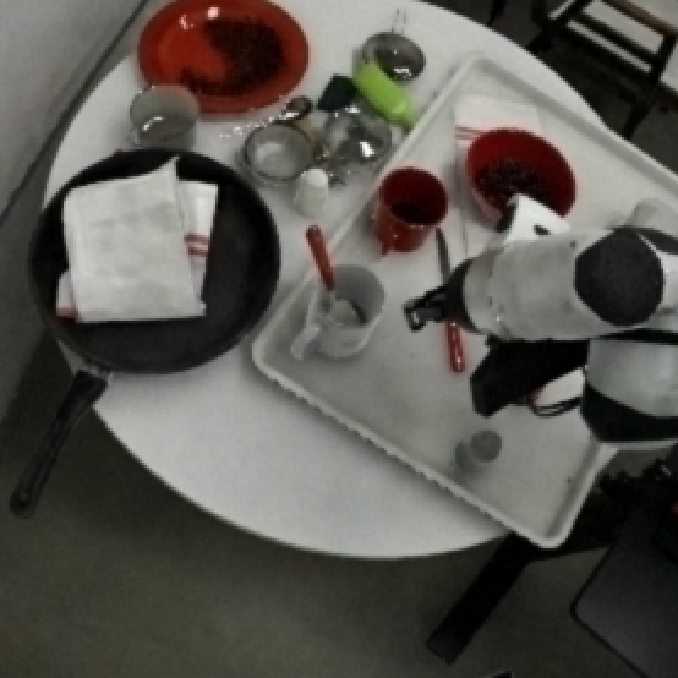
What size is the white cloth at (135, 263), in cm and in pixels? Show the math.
Actual span ~ 17.2 cm
Edge pixels: (131, 320), (142, 176)
Apparent span = sqrt((142 - 131)**2 + (320 - 176)**2) = 144 px
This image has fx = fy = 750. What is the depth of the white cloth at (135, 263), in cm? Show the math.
Depth = focal length * actual span / apparent span = 750 * 17.2 / 144 = 89.6 cm
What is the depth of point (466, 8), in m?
2.233
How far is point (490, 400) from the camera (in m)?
0.669
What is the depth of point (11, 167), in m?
1.083
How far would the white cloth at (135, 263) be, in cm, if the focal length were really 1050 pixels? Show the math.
Depth = focal length * actual span / apparent span = 1050 * 17.2 / 144 = 125.4 cm
